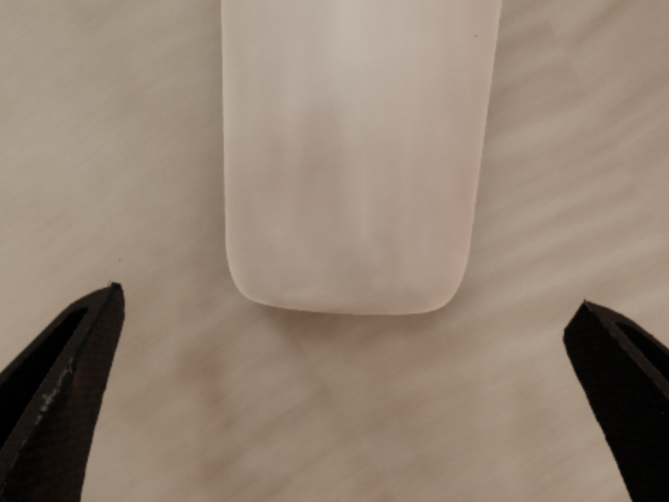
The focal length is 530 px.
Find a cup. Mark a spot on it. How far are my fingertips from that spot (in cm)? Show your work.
Where the fingertips would meet: at (351, 327), depth ≈ 12.0 cm
Cup: at (315, 99), depth ≈ 11.6 cm
Forward = object depth − fingertip depth = 11.6 − 12.0 = -0.4 cm
Right of the fingertips ≈ -0.8 cm
Down from the fingertips ≈ -5.0 cm
Total distance = √(forward² + right² + down²) = √((-0.4)² + (-0.8)² + (-5.0)²) = 5.1 cm
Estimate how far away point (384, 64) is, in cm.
11.3
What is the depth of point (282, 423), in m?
0.195
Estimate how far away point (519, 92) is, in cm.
18.4
